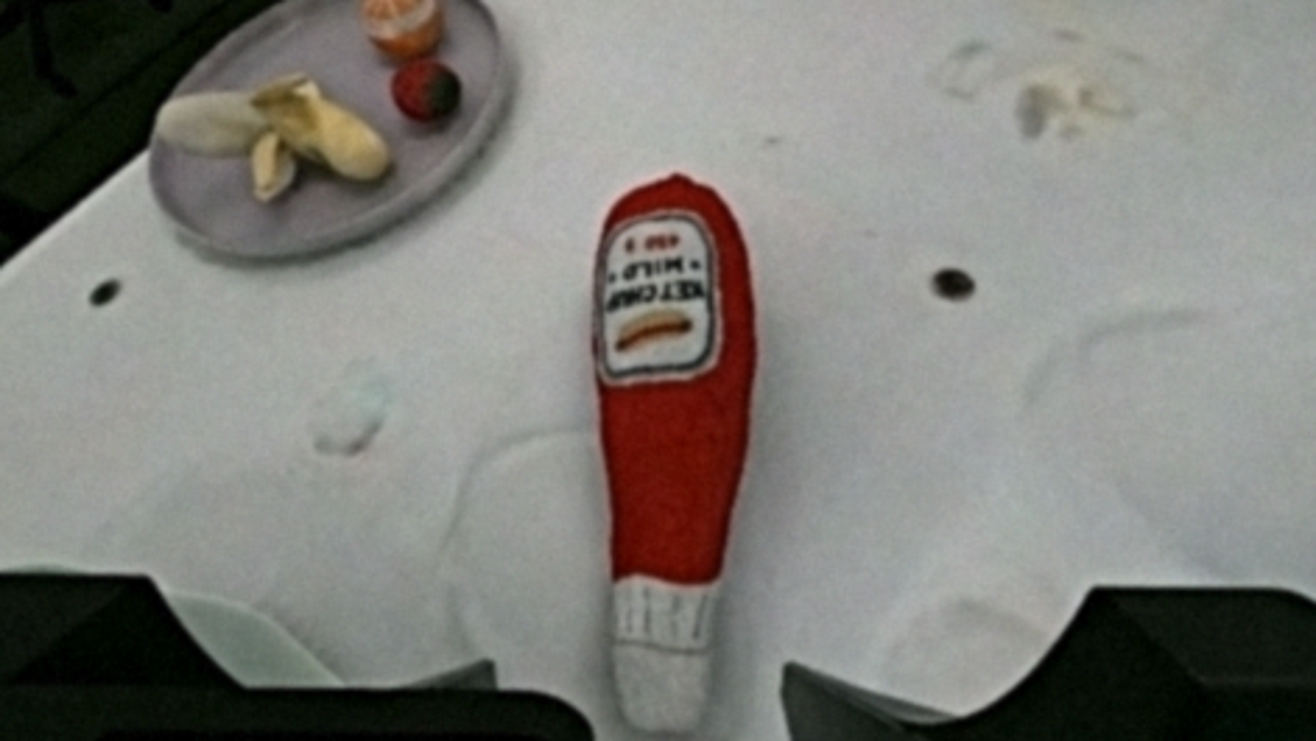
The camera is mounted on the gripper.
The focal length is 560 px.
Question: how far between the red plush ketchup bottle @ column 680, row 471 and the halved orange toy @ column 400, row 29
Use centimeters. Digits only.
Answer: 38.8

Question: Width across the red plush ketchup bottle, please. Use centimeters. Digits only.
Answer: 5.9

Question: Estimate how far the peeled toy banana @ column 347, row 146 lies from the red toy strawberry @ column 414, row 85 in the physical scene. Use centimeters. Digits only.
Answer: 6.0

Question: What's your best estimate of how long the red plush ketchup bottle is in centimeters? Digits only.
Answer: 22.1

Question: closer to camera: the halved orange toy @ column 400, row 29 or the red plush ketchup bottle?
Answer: red plush ketchup bottle

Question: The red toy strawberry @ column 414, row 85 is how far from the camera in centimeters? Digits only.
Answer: 36.7

